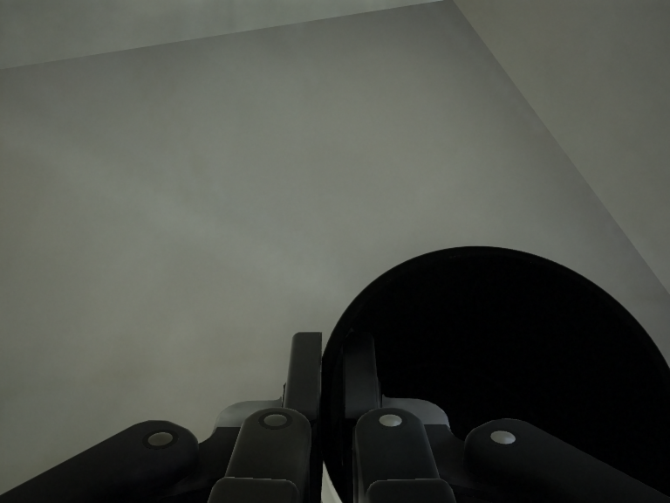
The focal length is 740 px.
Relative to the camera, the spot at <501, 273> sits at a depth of 0.177m.
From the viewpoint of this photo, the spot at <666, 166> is 0.261m away.
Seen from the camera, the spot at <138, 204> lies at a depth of 0.275m.
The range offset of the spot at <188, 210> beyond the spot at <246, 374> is 0.036m.
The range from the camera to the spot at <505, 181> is 0.301m.
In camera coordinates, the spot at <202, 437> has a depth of 0.225m.
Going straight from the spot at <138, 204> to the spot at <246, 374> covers 0.081m.
